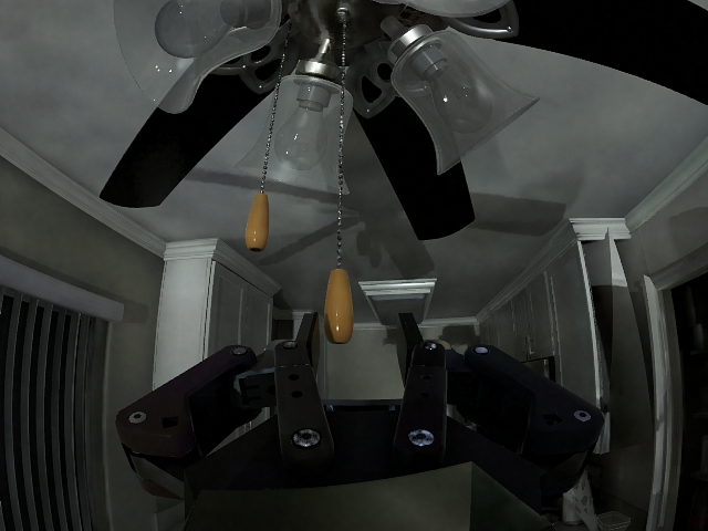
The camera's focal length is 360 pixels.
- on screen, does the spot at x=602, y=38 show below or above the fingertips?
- Above
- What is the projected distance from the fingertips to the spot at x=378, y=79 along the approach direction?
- 29.9cm
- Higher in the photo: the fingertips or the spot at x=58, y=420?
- The fingertips
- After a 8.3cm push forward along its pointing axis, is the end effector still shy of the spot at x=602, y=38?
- Yes
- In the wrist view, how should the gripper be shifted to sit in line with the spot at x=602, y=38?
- Right 29.9cm, up 27.2cm
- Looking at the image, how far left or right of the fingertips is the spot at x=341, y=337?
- Left 0.9cm
